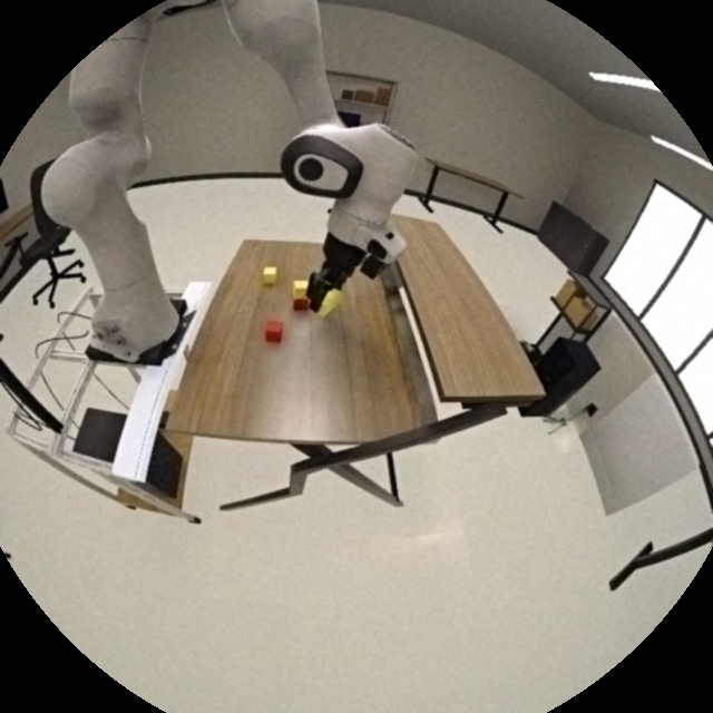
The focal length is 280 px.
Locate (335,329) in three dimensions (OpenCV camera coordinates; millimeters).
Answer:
(-43, -57, 574)

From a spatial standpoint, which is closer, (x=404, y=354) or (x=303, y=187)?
(x=303, y=187)

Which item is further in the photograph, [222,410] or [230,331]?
[230,331]

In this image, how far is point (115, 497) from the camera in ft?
2.083

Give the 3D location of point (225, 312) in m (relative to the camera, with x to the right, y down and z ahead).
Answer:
(-0.282, -0.095, 0.550)

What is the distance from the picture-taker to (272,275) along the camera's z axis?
0.623 m

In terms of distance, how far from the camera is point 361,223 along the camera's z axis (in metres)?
0.363

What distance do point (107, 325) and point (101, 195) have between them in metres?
0.276

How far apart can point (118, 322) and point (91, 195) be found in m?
0.254

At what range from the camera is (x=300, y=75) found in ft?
0.810

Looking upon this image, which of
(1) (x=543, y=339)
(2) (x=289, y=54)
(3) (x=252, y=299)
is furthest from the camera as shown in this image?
(1) (x=543, y=339)

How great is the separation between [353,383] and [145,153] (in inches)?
21.50

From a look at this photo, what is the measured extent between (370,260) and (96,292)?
0.831 m

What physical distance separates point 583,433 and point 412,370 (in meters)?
1.690

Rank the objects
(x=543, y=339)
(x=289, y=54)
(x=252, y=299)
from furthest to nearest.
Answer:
(x=543, y=339) > (x=252, y=299) > (x=289, y=54)

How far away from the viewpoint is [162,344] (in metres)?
0.440

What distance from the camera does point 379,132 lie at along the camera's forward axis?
26.5 centimetres

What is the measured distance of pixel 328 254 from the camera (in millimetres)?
427

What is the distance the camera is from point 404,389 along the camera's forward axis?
0.504 meters

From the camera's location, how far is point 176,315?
485 mm

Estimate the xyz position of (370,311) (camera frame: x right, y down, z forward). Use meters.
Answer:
(0.032, -0.104, 0.633)

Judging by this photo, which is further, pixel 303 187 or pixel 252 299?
pixel 252 299

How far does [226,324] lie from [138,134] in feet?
1.333
